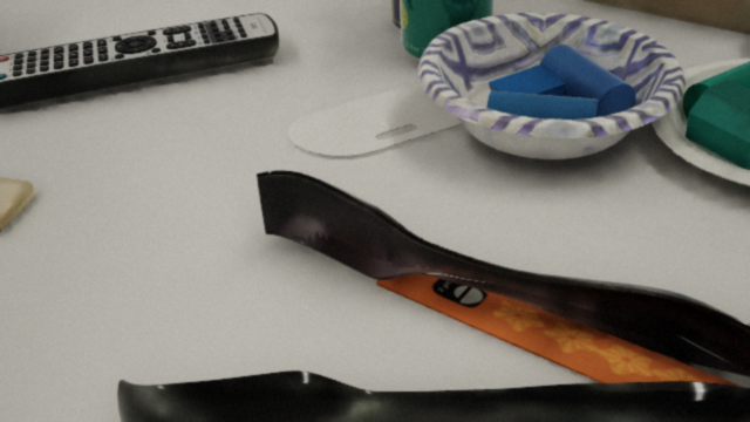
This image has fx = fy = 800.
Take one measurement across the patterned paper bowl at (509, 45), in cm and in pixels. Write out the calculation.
True size ≈ 14.2 cm
Edge pixels: (421, 86), (685, 86)
Size in pixels = 685 − 421 = 264 px
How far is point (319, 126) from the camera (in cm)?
49.9
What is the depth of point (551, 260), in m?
0.380
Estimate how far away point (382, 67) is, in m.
0.565
